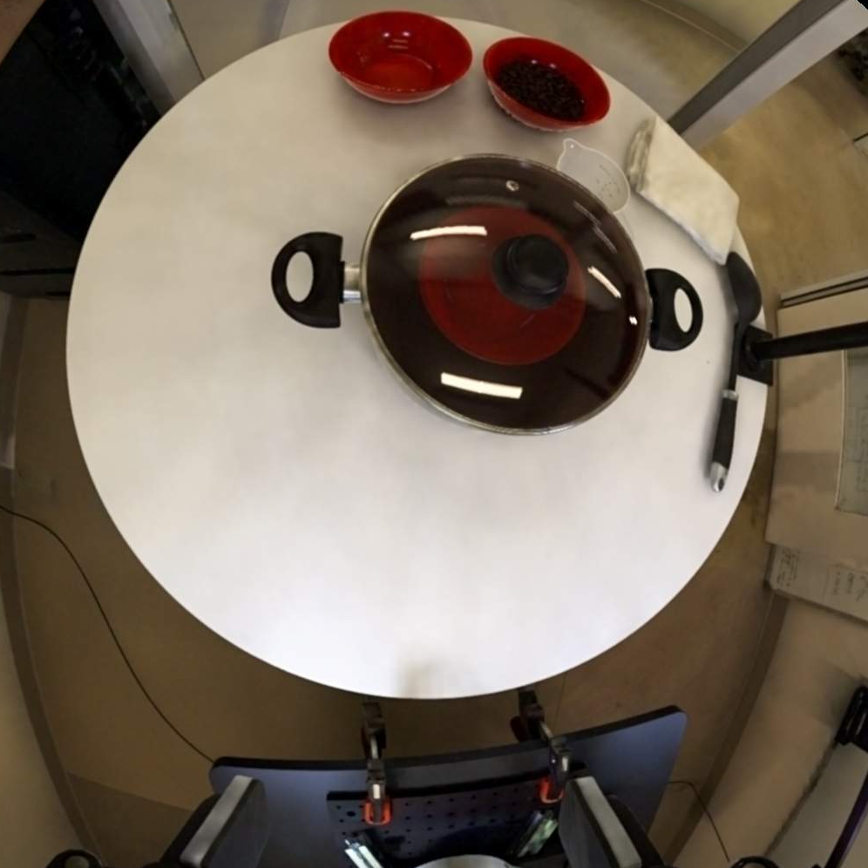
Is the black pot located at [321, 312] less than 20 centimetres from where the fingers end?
no
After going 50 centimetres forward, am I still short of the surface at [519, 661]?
no
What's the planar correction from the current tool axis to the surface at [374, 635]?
To center the surface at [374, 635] on the tool axis, the gripper moves 5 centimetres left and 8 centimetres down.
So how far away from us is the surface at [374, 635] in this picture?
I'd estimate 45 centimetres.
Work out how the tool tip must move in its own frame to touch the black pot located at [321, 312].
Shift 7 centimetres left, 21 centimetres up and 21 centimetres forward.
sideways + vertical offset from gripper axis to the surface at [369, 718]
The sideways and vertical offset from the gripper's axis to the surface at [369, 718] is 6 centimetres left and 18 centimetres down.
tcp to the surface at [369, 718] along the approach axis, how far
The surface at [369, 718]: 36 centimetres.
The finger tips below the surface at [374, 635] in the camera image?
Yes.
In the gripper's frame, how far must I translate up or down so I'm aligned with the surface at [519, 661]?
The up/down offset of the surface at [519, 661] from the tool axis, in the gripper frame, is 12 centimetres down.
